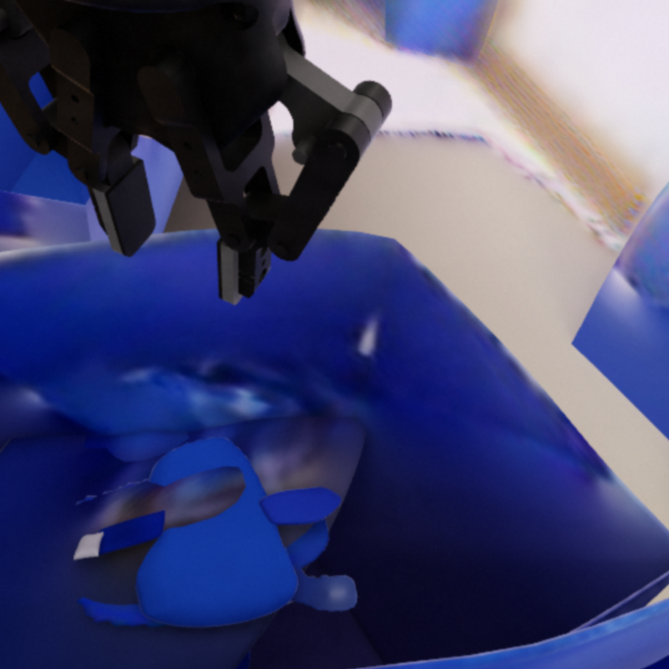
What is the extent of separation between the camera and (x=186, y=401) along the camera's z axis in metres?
0.77

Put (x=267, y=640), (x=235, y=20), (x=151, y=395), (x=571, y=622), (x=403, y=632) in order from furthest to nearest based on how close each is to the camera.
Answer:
(x=267, y=640) > (x=403, y=632) > (x=151, y=395) > (x=571, y=622) > (x=235, y=20)

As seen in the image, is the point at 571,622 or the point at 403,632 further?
the point at 403,632

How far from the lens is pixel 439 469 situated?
2.472 feet

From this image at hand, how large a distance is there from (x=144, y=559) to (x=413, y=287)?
43.1 cm

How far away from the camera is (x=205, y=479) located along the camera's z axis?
2.255 feet

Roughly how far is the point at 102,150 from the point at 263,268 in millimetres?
69

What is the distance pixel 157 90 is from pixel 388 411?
68.3cm

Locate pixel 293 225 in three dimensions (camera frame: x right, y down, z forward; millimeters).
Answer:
(-12, -34, 176)

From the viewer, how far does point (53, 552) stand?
618 mm

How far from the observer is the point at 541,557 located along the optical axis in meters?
0.65

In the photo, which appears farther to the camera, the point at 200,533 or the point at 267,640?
the point at 267,640

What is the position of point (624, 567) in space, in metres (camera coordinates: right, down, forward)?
(0.278, 0.224, 0.540)

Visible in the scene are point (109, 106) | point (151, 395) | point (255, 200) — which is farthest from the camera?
point (151, 395)

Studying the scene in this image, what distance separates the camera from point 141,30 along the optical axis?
0.14 meters

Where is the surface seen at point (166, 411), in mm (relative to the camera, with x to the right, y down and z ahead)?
(-228, 105, 770)

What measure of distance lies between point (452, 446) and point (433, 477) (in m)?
0.08

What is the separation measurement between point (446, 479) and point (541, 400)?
22.2cm

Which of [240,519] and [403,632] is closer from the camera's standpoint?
[240,519]

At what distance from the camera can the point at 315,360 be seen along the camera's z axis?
78.4cm

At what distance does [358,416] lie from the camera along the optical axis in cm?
85.8

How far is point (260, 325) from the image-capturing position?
2.413 ft

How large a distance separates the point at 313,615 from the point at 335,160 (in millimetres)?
1112
